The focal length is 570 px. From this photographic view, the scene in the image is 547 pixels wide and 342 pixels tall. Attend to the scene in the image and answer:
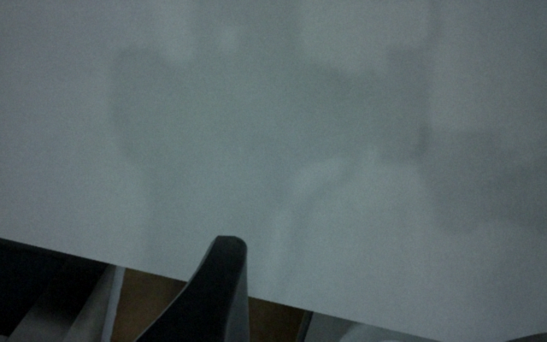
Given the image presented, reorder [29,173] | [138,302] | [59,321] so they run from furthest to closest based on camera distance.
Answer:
[138,302]
[59,321]
[29,173]

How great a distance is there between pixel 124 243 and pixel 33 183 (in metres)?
0.058

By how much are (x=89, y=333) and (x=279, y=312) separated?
390 millimetres

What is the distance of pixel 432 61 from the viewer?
0.290 m

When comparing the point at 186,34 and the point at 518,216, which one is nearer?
the point at 186,34

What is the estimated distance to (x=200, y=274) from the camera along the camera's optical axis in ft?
0.302

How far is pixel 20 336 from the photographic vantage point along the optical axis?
0.743m

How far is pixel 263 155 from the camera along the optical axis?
0.995ft

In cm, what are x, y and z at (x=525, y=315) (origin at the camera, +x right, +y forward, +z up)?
(14.8, 33.4, -8.5)

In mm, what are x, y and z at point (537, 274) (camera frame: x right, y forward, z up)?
(151, 326, -59)

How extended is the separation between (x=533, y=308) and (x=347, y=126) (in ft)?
0.517

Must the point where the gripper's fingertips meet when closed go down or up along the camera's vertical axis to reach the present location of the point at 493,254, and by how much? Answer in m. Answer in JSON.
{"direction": "down", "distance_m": 0.027}

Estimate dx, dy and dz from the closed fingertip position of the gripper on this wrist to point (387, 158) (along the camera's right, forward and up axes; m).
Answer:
(0.017, 0.191, 0.027)

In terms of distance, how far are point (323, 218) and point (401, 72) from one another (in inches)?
3.50

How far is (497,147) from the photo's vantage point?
30.3cm

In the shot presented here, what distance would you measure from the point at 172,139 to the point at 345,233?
4.28 inches

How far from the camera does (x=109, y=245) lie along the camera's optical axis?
31.8cm

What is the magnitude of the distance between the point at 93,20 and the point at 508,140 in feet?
0.734

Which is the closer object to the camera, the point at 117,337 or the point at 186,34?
the point at 186,34

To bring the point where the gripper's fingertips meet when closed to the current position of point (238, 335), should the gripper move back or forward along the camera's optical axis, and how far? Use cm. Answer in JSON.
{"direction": "back", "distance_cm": 2.0}

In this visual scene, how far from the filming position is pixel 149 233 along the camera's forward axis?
0.316 metres

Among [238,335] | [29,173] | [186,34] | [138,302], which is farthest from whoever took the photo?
[138,302]

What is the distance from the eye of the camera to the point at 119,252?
31.9 centimetres

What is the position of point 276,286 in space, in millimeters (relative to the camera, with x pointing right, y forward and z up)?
(2, 327, -67)

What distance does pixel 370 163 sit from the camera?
0.305m

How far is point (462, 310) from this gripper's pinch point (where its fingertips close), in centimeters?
23.7

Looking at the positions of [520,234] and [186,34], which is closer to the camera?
[186,34]
